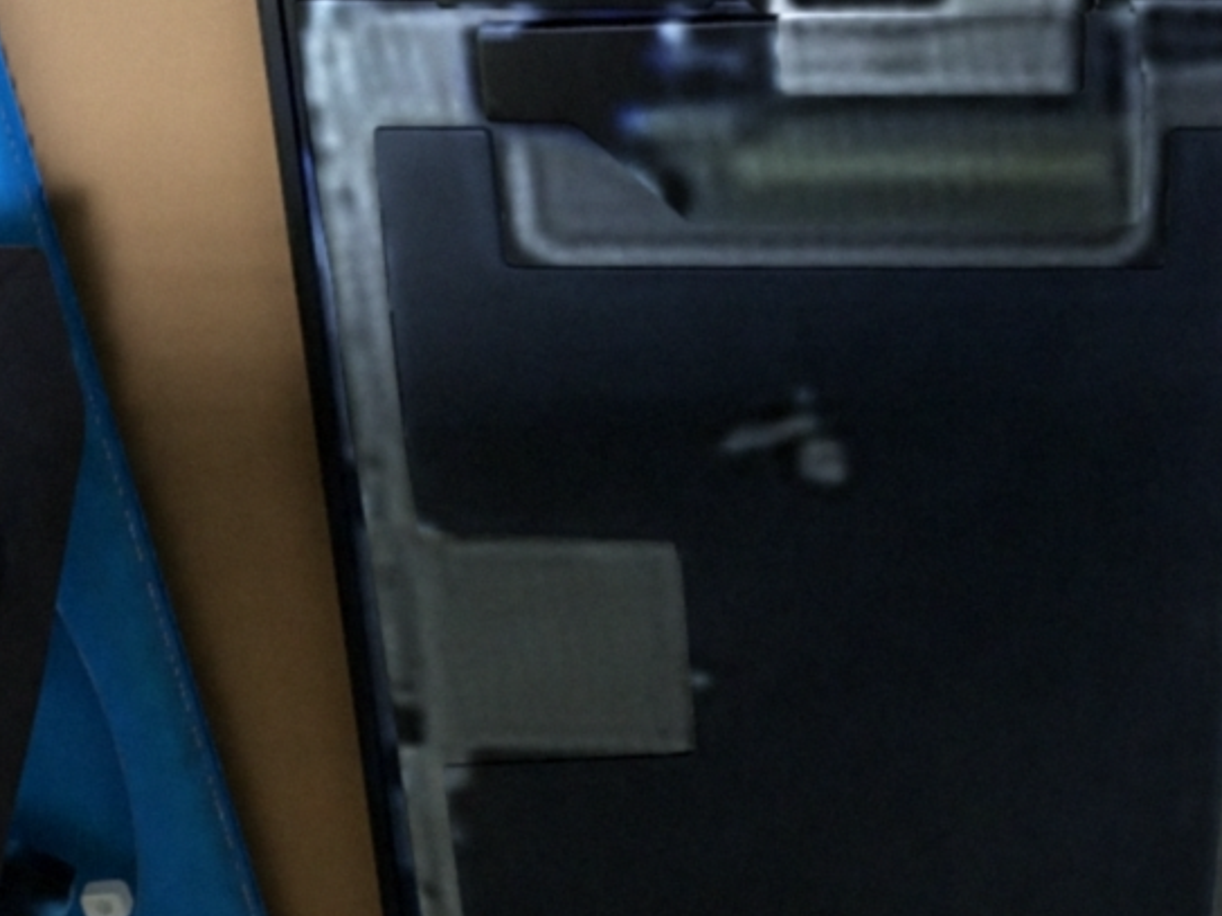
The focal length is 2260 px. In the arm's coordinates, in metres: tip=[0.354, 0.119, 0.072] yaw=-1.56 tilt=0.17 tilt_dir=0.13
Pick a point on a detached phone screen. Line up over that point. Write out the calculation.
Detached phone screen: pixel (944, 100)
Spot straight below the gripper: (796, 261)
Offset right in the picture ≈ 0.009 m
Offset up in the picture ≈ 0.012 m
Picture right, in the arm's axes = (cos(yaw), sin(yaw)) = (cos(-1.56), sin(-1.56)) = (0.011, -1.000)
Picture up, in the arm's axes = (-sin(yaw), cos(yaw)) = (1.000, 0.011)
Move = offset right * picture right + offset up * picture up = 0.009 * (0.011, -1.000) + 0.012 * (1.000, 0.011) = (0.012, -0.009) m
New position = tip + move = (0.354, 0.119) + (0.012, -0.009) = (0.366, 0.110) m
Distance to move = sqrt(0.012^2 + (-0.009)^2) = 0.015 m
Lined up already (within 0.02 m)? 0.015 < 0.02, so yes
